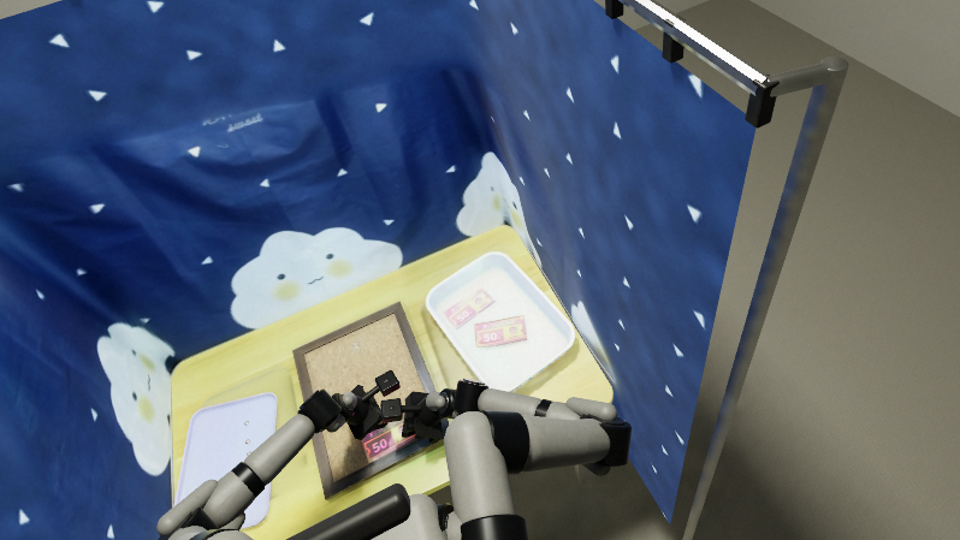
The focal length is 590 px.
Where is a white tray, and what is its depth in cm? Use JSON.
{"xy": [496, 367], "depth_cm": 141.3}
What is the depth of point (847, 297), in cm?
219.8
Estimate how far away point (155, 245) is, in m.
1.347
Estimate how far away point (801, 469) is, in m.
1.827
